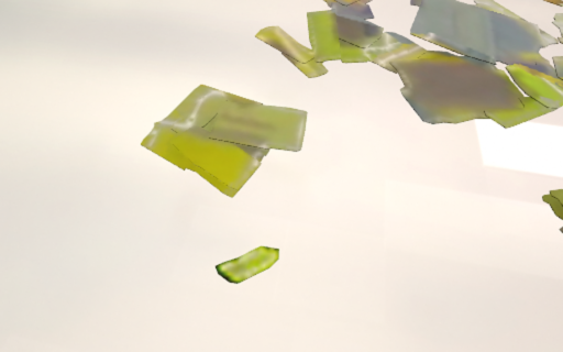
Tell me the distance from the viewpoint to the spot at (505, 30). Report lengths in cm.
16.0
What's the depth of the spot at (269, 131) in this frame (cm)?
12.3
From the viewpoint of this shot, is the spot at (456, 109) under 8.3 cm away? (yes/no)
No
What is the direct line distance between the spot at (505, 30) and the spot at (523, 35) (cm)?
0.9
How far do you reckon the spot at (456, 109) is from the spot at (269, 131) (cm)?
7.1
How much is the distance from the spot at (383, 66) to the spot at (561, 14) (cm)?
10.6
